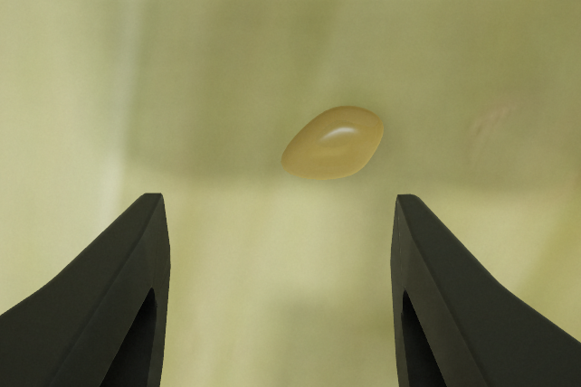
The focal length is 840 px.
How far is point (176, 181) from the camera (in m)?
0.176
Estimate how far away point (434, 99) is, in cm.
16.0
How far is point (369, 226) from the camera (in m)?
0.180
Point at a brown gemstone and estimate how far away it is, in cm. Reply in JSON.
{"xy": [343, 153], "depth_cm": 16.1}
